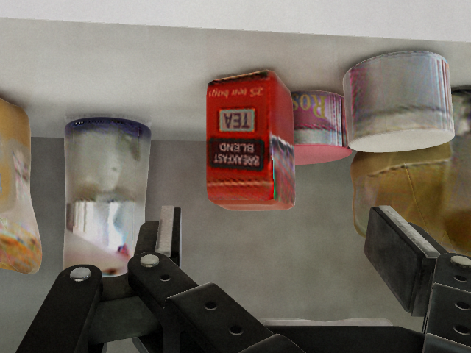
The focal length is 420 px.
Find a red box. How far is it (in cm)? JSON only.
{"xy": [244, 132], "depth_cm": 21.2}
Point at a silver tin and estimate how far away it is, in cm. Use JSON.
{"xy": [366, 97], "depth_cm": 19.9}
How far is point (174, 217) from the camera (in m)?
0.15
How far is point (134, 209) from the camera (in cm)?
30.0
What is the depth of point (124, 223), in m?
0.29
